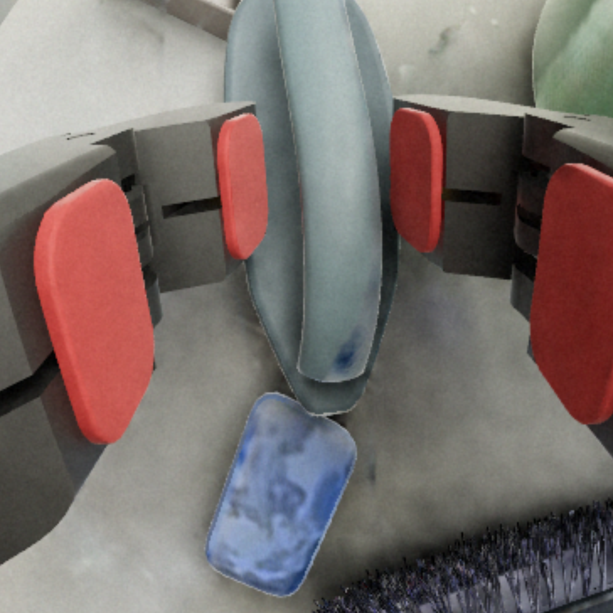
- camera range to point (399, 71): 23.5 centimetres
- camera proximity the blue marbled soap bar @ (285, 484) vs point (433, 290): The blue marbled soap bar @ (285, 484)
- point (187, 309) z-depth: 22.3 centimetres
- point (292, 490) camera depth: 19.6 centimetres
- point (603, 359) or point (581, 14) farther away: Point (581, 14)
